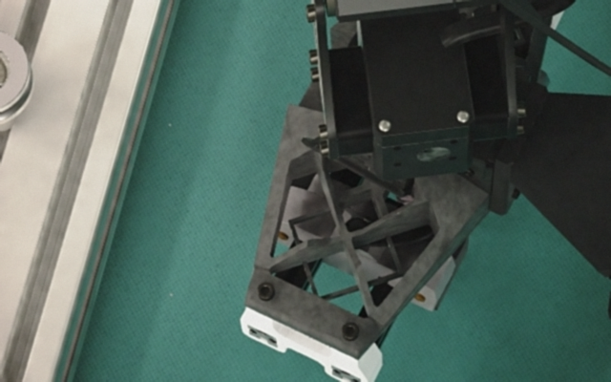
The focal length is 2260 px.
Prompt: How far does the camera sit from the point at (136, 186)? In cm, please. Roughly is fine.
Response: Roughly 83 centimetres.

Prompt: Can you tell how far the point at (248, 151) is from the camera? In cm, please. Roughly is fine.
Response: Roughly 84 centimetres.

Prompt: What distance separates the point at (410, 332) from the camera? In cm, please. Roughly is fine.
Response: Roughly 81 centimetres.

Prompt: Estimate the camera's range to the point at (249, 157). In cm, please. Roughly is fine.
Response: Roughly 84 centimetres.

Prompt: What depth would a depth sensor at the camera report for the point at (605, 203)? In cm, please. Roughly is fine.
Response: Roughly 65 centimetres.

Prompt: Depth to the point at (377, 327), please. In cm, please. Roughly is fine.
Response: Roughly 69 centimetres.

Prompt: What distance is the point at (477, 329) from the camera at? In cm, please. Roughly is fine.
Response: Roughly 81 centimetres.

